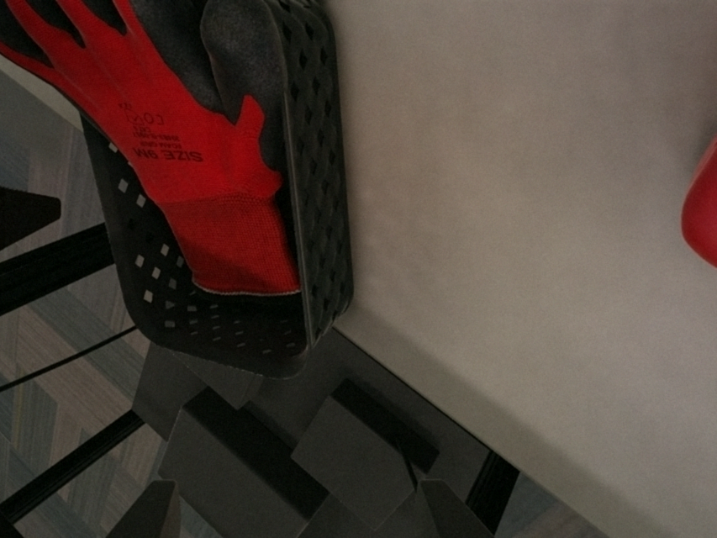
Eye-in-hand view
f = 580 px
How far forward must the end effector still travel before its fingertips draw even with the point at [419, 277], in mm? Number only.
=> 201
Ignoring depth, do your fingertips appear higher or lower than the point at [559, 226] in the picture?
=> lower
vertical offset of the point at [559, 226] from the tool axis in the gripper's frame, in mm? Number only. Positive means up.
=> -15
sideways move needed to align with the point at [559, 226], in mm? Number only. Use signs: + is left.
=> -120
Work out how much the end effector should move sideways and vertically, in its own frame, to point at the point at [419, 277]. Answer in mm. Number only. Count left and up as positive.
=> (-69, -58)
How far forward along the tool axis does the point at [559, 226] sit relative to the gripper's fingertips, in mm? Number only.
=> 167
